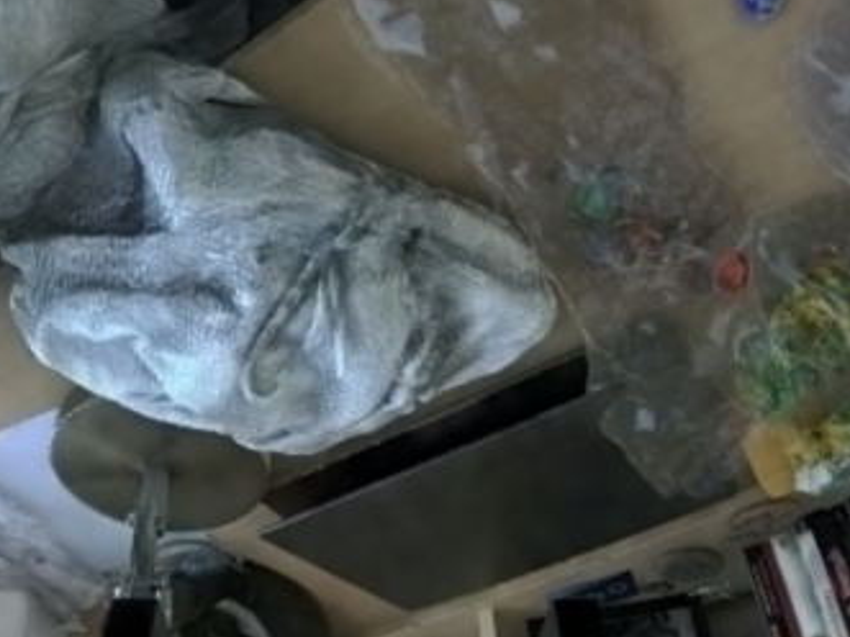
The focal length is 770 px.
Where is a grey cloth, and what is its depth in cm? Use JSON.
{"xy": [304, 319], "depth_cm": 36.8}
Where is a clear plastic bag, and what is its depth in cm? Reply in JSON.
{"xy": [512, 75], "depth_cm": 34.1}
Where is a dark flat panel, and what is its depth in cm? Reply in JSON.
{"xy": [496, 468], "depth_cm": 55.2}
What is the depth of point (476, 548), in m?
0.664
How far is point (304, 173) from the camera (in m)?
0.357
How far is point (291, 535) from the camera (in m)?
0.610
